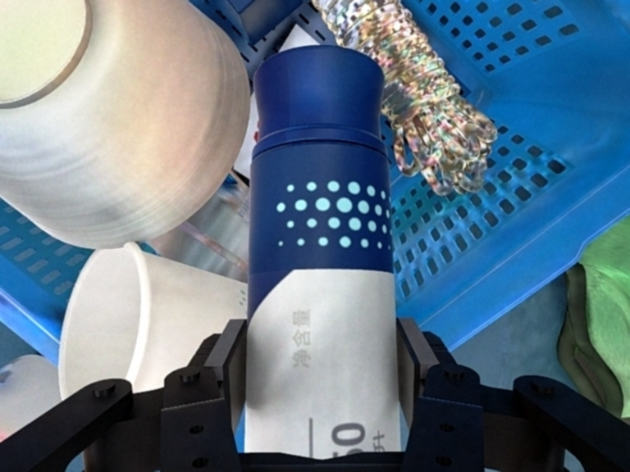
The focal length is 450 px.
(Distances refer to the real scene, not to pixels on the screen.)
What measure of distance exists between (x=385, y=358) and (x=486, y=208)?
0.281 ft

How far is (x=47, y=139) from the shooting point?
14.0 centimetres

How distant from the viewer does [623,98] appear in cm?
14.8

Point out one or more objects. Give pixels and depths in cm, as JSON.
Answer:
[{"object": "white bottle", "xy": [306, 188], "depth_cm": 13.1}]

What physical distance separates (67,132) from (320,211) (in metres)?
0.084

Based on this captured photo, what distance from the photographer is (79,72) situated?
0.139 metres

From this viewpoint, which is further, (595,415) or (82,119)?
(82,119)

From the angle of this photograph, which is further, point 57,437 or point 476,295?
point 476,295

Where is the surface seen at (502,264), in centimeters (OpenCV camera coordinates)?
(6.6, 1.0, 15.8)

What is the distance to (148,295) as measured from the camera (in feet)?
0.529

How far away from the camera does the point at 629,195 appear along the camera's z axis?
14.3cm

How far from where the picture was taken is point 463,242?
26.9 cm

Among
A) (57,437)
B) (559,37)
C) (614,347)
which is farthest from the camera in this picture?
(614,347)

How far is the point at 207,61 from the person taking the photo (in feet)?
0.536

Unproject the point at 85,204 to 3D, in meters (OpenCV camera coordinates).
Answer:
(-0.080, -0.011, 0.156)

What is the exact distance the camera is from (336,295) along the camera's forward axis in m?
0.126

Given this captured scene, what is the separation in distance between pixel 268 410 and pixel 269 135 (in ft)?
0.271

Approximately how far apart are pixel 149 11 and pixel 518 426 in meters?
0.162
